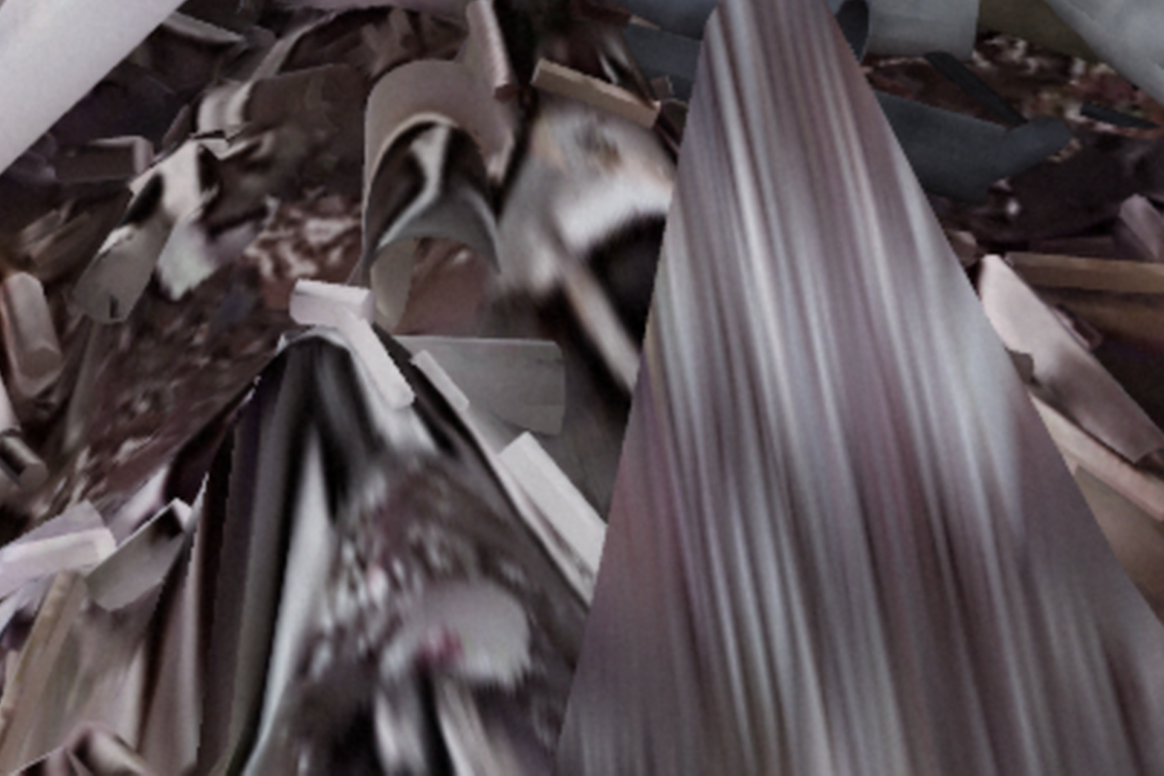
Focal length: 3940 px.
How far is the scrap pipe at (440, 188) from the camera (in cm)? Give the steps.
True span ≈ 4.3 cm
Opposite edges: (365, 198), (488, 183)
Apparent span = √((488 - 365)² + (198 - 183)²) = 124 px
Depth = focal length · true span / apparent span = 3940 · 4.3 / 124 = 136.6 cm
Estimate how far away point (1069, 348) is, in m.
1.431
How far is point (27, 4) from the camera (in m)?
1.386
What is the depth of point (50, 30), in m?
1.389
